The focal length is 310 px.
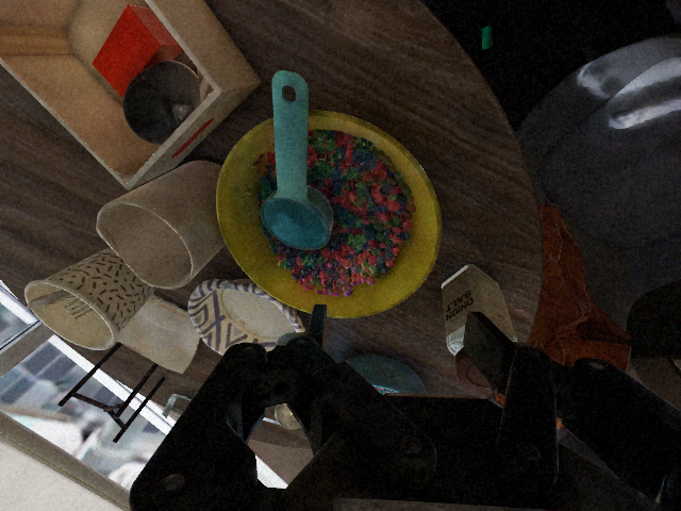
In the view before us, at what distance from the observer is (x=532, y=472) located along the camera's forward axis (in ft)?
0.207

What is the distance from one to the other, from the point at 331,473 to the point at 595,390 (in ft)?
0.319

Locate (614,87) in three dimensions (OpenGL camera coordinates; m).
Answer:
(0.625, 0.382, -0.701)

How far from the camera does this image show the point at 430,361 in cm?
39.0

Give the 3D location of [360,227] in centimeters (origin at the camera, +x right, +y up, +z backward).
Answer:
(1.7, 2.4, -25.9)

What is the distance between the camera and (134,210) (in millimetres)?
262

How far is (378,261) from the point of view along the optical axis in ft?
0.907

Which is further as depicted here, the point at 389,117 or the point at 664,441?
the point at 389,117

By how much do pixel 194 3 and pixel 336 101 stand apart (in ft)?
0.376

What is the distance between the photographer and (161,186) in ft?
0.771

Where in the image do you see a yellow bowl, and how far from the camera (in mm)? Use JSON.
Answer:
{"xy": [241, 207], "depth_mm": 261}

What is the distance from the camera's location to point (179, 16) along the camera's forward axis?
0.191 m

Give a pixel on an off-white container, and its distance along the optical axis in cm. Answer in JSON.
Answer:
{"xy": [156, 237], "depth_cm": 28.6}

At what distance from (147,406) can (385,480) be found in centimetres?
129.4

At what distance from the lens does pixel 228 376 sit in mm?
95

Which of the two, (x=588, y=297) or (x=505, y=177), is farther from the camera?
(x=588, y=297)

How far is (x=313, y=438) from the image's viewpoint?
100 mm

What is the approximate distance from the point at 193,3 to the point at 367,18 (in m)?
0.119

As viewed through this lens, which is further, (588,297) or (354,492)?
(588,297)

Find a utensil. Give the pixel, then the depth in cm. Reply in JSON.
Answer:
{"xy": [289, 126], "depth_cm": 18.9}
